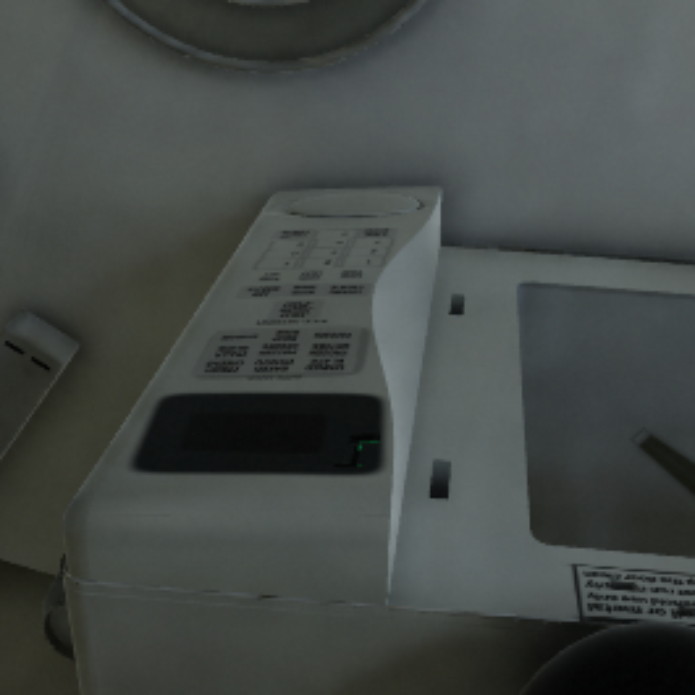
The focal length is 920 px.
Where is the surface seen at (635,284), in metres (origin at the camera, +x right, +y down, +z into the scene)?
(0.162, -0.036, 0.499)

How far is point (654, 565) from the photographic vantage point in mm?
306

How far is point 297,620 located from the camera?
0.964ft

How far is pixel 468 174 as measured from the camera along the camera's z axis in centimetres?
52.9

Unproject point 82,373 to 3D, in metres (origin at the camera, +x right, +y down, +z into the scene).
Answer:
(-0.172, 0.015, 0.637)

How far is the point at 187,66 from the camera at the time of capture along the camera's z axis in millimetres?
524

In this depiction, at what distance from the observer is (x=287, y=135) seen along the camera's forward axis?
535 mm

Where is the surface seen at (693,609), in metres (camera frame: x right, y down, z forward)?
(0.111, 0.083, 0.289)

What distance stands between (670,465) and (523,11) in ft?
0.915

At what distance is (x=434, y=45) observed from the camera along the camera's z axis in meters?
0.497

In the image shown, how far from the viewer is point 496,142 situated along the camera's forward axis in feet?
1.698

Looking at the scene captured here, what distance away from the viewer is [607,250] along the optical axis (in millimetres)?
539

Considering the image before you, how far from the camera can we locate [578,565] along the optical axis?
30.7 centimetres
